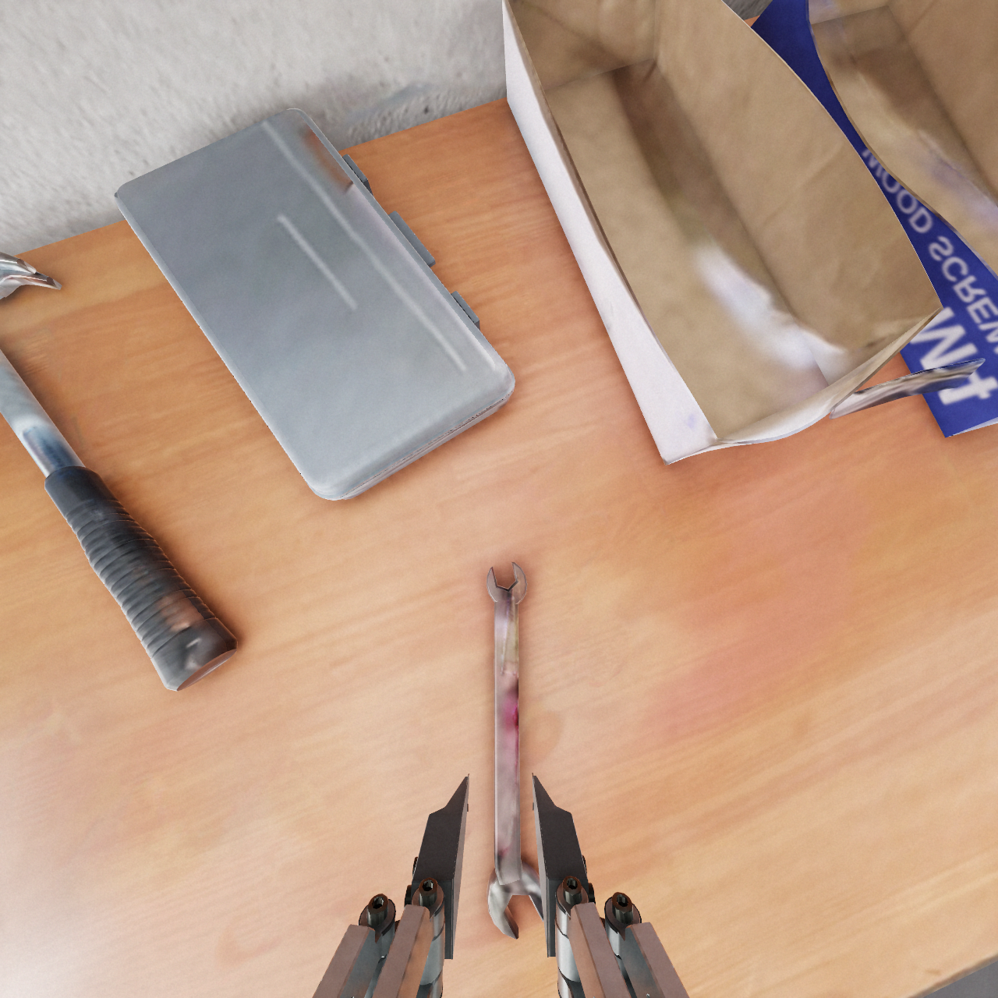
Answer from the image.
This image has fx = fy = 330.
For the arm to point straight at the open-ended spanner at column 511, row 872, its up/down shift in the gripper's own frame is 2 inches down.
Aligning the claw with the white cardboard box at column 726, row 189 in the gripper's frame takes 6 inches to the right and 14 inches up.
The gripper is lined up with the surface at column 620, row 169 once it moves 3 inches to the right and 15 inches up.
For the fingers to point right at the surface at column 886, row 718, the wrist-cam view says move up.
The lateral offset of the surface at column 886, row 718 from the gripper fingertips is 9 inches to the right.
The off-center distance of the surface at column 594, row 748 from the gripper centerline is 2 inches to the right.
